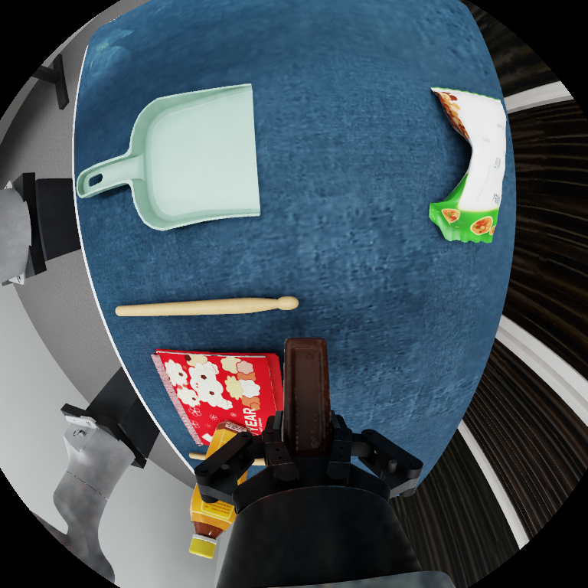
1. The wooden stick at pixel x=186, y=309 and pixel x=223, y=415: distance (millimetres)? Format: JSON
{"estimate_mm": 177}
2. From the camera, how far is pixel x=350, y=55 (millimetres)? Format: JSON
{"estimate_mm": 154}
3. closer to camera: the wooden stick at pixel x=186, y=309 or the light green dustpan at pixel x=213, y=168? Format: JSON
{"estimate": "light green dustpan"}
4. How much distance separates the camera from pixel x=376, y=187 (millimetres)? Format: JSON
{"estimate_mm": 211}
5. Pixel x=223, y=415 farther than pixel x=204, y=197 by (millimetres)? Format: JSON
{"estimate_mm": 96}
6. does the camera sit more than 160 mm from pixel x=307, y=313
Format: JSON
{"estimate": true}
